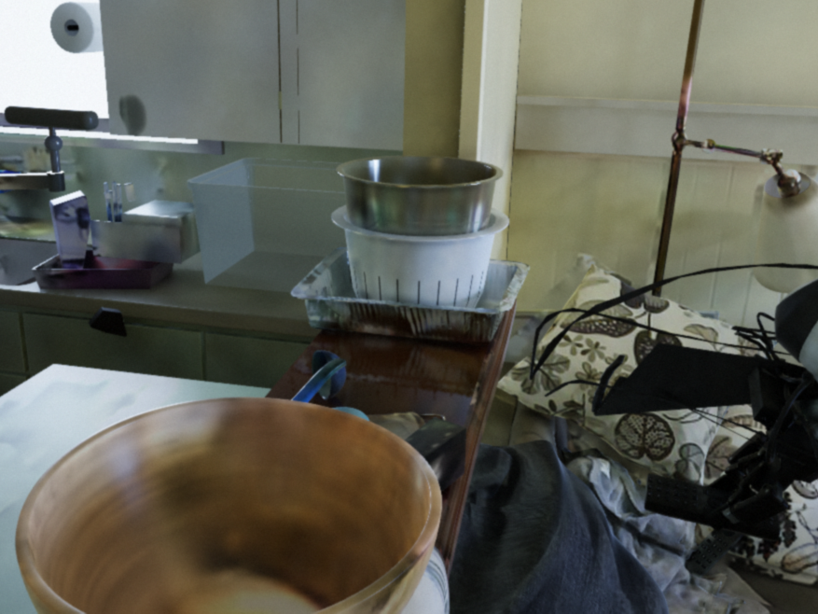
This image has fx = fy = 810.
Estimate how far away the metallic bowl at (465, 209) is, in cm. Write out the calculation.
True span ≈ 21.1 cm
Edges: (345, 195), (493, 195)
Span in the image = 493 − 345 = 148 px
Distance = focal length × true span ÷ span in the image = 810 × 21.1 ÷ 148 = 115.5 cm
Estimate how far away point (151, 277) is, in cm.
183.9
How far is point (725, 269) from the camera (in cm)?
102.1
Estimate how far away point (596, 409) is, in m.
1.200
